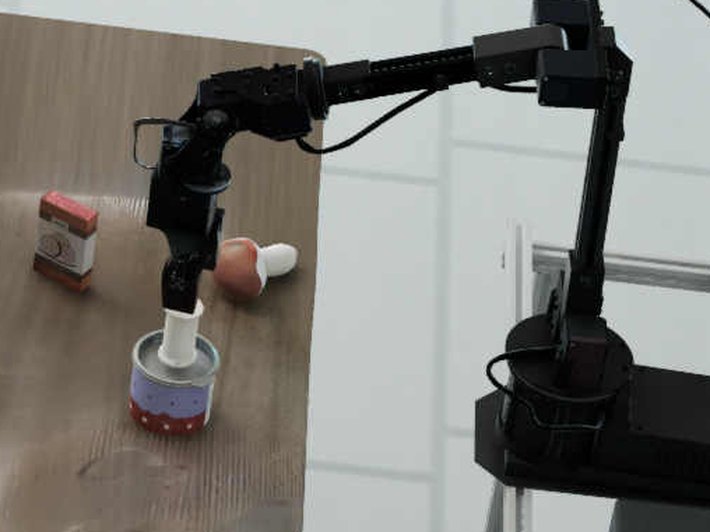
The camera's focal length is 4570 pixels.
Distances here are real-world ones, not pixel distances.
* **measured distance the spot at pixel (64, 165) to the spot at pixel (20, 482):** 0.4 m
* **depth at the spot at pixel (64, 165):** 3.8 m
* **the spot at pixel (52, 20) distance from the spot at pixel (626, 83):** 0.8 m
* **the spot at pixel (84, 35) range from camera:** 4.0 m
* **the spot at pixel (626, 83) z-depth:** 3.4 m
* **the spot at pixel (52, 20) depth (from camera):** 4.0 m
